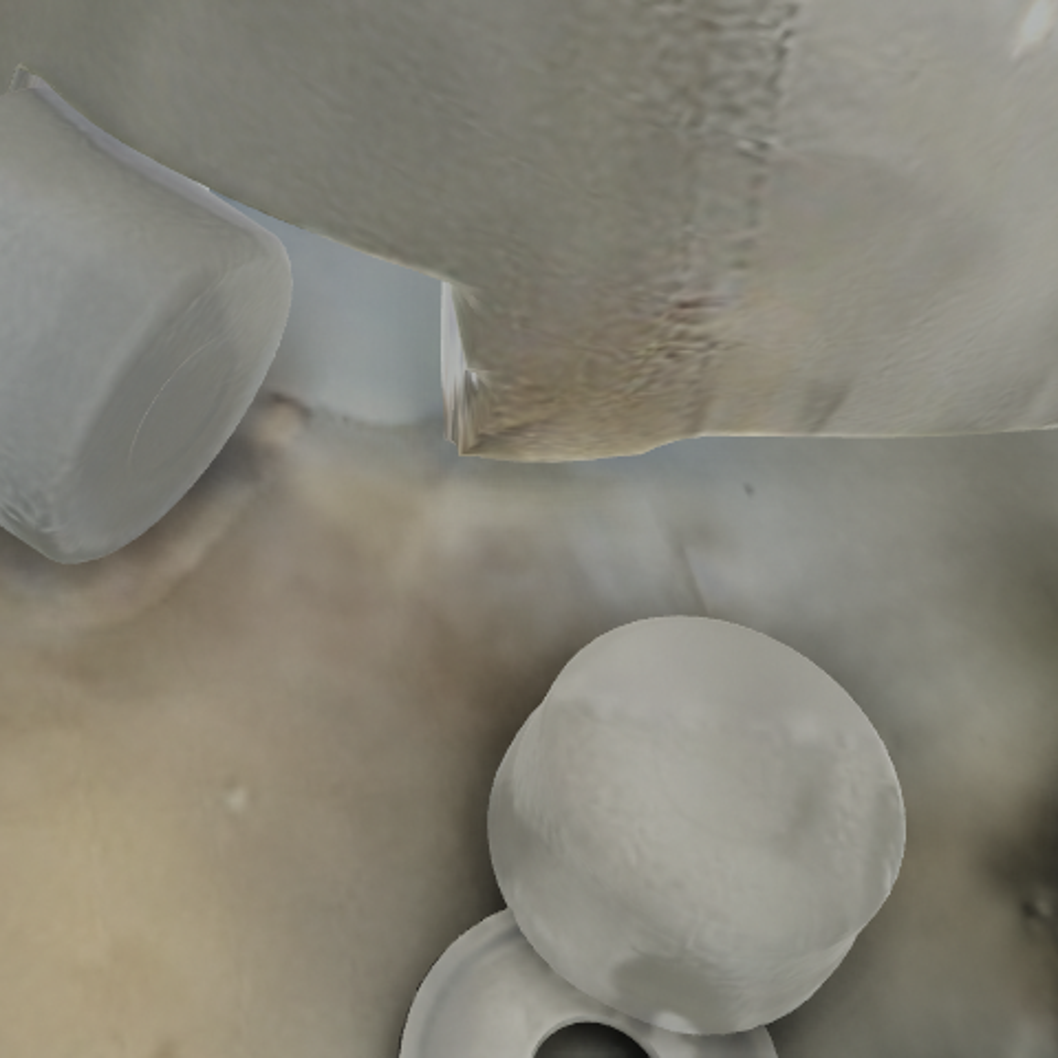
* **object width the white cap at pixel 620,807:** 52 millimeters
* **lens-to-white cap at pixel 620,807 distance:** 220 millimeters
